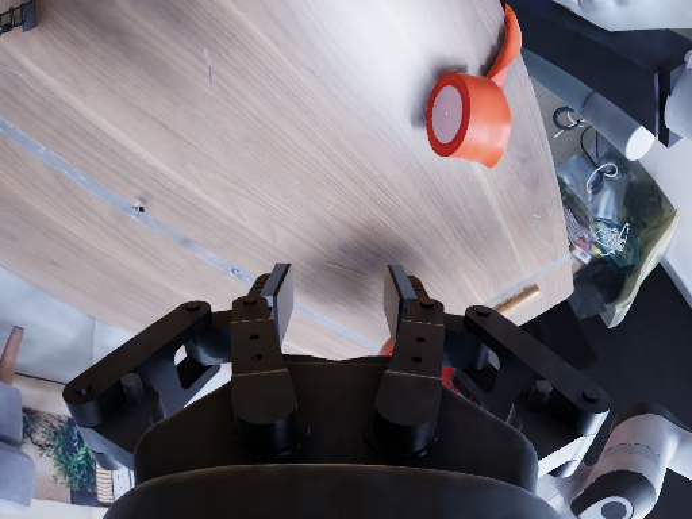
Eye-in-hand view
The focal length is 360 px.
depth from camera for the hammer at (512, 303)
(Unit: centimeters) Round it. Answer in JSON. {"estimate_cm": 71}
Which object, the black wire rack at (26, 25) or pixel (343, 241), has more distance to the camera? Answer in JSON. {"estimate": "pixel (343, 241)"}
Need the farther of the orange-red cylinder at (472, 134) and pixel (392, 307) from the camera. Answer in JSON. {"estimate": "orange-red cylinder at (472, 134)"}
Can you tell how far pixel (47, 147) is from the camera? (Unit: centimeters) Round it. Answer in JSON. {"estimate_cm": 29}
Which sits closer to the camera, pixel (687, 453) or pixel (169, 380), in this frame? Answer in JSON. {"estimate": "pixel (169, 380)"}
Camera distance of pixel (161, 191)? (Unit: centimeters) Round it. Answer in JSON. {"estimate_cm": 37}
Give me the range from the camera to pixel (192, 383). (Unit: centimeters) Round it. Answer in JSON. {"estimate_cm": 10}
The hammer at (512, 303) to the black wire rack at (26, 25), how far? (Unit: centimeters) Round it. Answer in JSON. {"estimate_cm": 89}
